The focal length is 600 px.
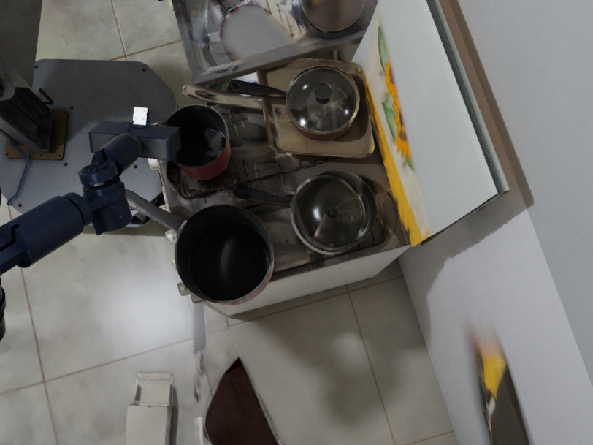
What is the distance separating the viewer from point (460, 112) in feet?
3.490

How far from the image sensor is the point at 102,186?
1.009 metres

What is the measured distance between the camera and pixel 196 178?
1.448m

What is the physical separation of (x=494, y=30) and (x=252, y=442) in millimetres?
1640

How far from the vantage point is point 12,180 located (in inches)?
75.57

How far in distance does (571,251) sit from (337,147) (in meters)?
0.640

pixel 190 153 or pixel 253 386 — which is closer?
pixel 190 153

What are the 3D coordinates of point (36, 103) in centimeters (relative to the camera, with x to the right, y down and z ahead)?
(-79.5, -36.4, 182.6)

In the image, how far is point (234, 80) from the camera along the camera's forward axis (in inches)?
55.69

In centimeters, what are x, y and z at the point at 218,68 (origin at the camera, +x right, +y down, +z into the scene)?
(-19.1, -37.5, 147.2)

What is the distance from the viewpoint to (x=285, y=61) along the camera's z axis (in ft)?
4.901

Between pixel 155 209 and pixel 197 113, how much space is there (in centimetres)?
26.2

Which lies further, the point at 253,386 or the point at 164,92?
the point at 253,386

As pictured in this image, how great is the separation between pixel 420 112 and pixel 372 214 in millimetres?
288

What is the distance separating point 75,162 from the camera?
1.933 meters

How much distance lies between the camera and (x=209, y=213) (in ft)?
4.368

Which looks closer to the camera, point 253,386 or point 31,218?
point 31,218
